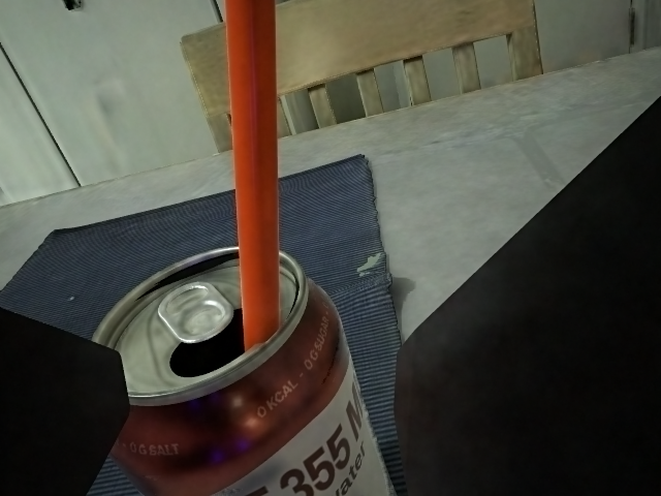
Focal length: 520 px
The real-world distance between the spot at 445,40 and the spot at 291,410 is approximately 610 millimeters.
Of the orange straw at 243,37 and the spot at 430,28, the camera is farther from the spot at 430,28.
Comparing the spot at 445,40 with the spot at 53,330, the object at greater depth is the spot at 445,40.
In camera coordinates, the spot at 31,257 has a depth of 497 millimeters.
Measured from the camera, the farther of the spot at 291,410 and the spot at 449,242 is the spot at 449,242.
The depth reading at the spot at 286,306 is 126 millimeters.
